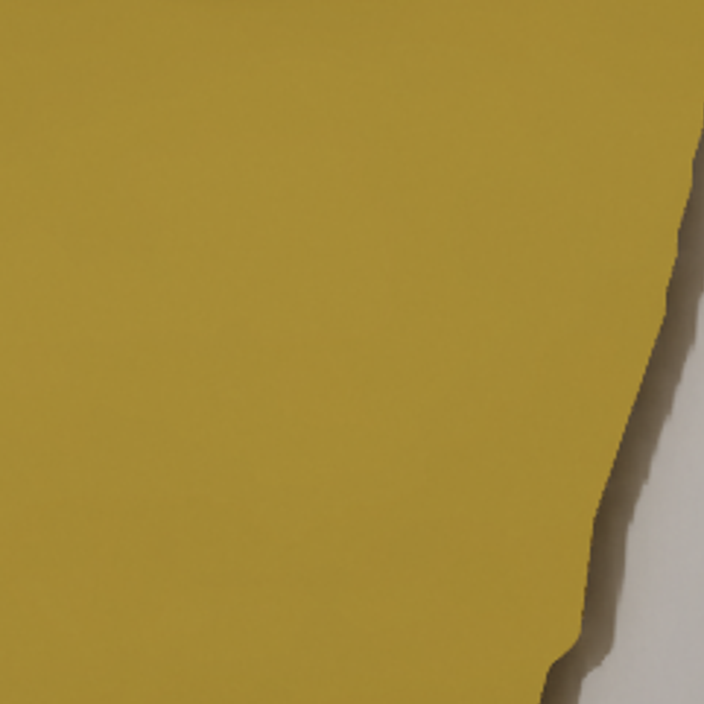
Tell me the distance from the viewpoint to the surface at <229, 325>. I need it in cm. About 15.3 cm from the camera.
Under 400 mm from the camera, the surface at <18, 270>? Yes.
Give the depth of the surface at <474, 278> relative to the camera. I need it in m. The camera is 0.150 m from the surface at <474, 278>.
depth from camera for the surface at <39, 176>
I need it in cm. 15.7 cm from the camera.
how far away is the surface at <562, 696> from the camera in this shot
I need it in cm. Looks like 15.0 cm.
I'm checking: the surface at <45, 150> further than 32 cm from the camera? No.
